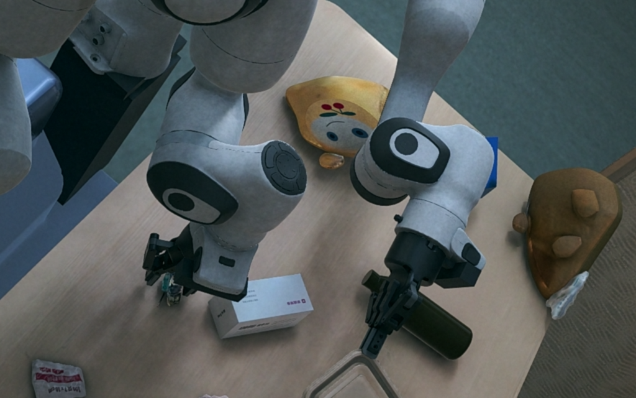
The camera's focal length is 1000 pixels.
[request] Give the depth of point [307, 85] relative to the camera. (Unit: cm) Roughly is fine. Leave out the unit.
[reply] 171
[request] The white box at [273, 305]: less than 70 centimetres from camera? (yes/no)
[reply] no
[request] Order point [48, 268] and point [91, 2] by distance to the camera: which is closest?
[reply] point [91, 2]
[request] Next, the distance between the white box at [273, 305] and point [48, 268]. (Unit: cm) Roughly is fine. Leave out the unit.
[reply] 32
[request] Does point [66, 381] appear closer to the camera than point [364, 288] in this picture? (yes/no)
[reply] yes
